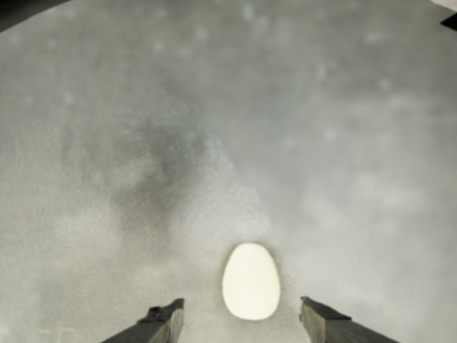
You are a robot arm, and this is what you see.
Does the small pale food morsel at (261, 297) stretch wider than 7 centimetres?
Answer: no
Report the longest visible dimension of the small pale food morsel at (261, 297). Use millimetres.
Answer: 50 millimetres
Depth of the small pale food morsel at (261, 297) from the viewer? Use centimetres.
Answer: 15.3 centimetres
